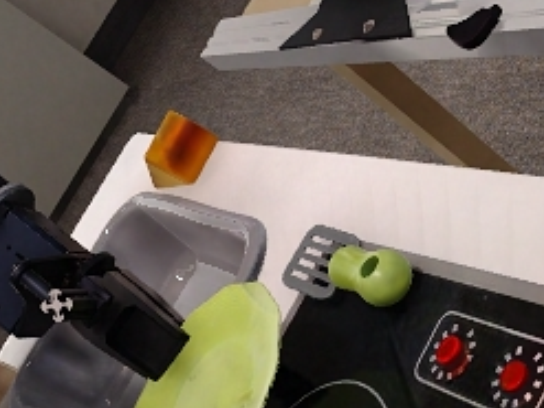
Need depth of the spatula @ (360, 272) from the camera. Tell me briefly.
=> Approximately 38.9 centimetres.
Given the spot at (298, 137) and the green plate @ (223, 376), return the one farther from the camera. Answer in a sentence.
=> It would be the spot at (298, 137).
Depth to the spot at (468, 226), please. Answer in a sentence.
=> It's roughly 39.0 centimetres from the lens.
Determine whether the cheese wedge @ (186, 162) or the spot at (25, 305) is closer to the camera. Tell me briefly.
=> Going with the spot at (25, 305).
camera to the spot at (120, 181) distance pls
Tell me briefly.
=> About 76.2 centimetres.
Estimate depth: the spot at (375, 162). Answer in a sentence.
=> It's roughly 47.6 centimetres from the lens.
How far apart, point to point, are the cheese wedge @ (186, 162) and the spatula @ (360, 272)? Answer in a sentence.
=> My estimate is 27.1 centimetres.
